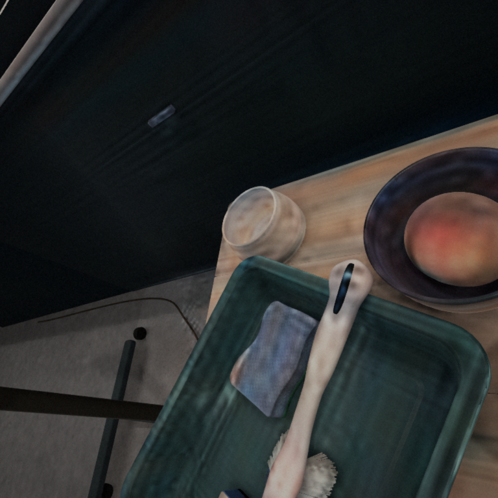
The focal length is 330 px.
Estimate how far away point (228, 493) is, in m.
0.34
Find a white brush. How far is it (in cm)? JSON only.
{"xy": [299, 480], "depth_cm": 29.0}
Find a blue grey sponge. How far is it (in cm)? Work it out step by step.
Location: (285, 335)
Edge pixels: (253, 403), (299, 310)
Size in the image = √((299 - 253)² + (403 - 310)²) = 104 px
True size ≈ 11.4 cm
Distance = focal length · true size / size in the image = 330 · 11.4 / 104 = 36.2 cm
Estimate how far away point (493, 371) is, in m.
0.28
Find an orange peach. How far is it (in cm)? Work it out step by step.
Location: (463, 228)
Edge pixels: (450, 192), (450, 284)
Size in the image = 284 - 192 = 92 px
True size ≈ 7.7 cm
Distance = focal length · true size / size in the image = 330 · 7.7 / 92 = 27.6 cm
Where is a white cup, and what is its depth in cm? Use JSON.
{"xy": [275, 216], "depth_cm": 42.8}
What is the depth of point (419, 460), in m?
0.28
